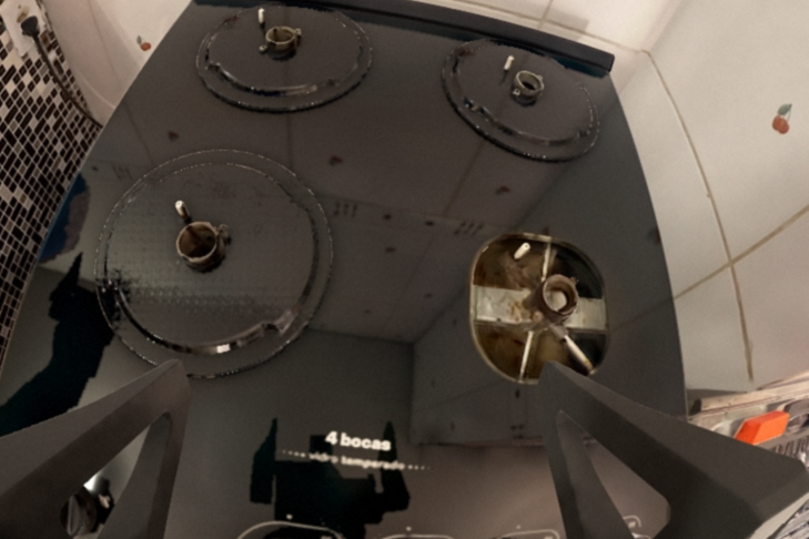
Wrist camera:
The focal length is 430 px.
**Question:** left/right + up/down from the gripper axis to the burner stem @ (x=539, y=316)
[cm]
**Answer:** 11.5 cm to the right, 7.8 cm down.

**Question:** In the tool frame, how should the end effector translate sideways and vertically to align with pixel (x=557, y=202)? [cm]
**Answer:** 15.6 cm to the right, 2.9 cm down.

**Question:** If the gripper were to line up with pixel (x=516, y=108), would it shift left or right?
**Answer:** Right.

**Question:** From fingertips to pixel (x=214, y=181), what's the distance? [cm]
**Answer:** 21.8 cm.

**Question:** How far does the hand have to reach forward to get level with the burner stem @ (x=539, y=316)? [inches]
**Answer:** 5.2 in.

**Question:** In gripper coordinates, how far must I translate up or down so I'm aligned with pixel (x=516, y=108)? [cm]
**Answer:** 3.6 cm up.

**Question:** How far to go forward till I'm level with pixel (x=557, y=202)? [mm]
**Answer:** 215 mm.

